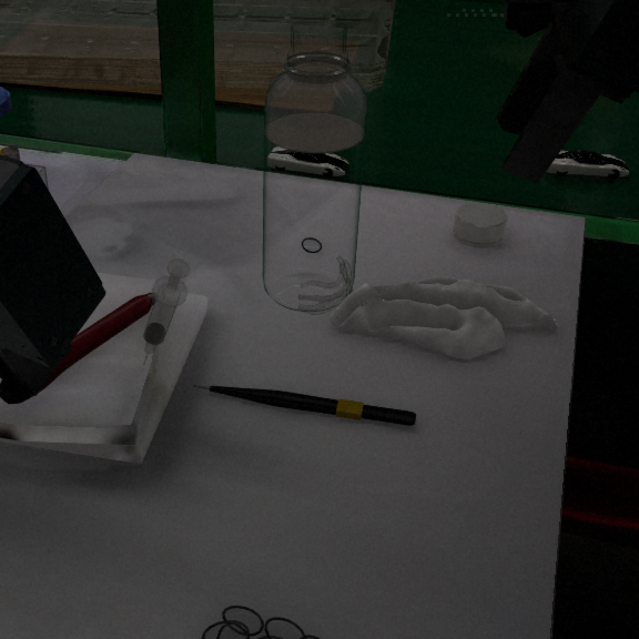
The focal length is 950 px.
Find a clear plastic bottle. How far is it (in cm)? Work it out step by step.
Pixel: (296, 114)
Edge pixels: (312, 314), (317, 18)
Apparent size = √((317 - 312)² + (314 - 18)²) = 296 px
Real size ≈ 18.7 cm
Depth = focal length × real size / apparent size = 950 × 18.7 / 296 = 60.0 cm
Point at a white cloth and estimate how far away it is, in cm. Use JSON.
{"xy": [423, 323], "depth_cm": 60.8}
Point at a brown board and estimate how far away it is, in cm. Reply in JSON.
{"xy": [130, 89], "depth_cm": 104.4}
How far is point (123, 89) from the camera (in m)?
1.044
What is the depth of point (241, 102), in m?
1.007
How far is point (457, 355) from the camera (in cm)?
58.9
